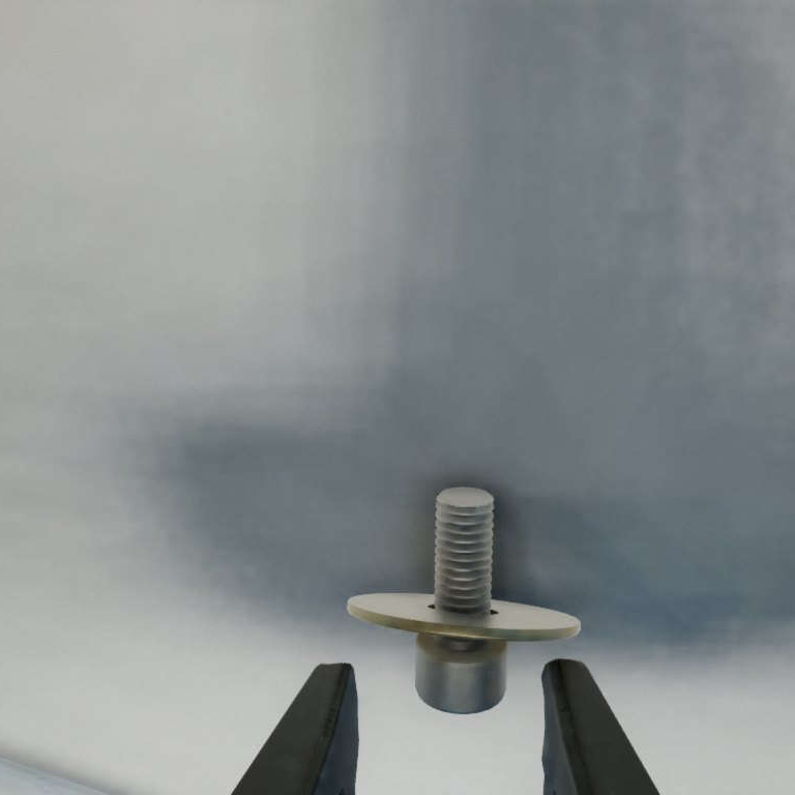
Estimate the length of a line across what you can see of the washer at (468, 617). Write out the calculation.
Real size ≈ 3.0 cm
Endpoints: (346, 607), (580, 628)
Size in pixels = sqrt((580 - 346)^2 + (628 - 607)^2) = 235 px
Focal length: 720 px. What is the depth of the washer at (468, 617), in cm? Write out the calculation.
Depth = focal length * real size / size in pixels = 720 * 3.0 / 235 = 9.2 cm
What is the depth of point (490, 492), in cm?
10.3
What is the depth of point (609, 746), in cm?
7.7
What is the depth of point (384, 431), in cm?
9.8
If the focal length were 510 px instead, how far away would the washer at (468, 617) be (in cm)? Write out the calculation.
Depth = focal length * real size / size in pixels = 510 * 3.0 / 235 = 6.5 cm
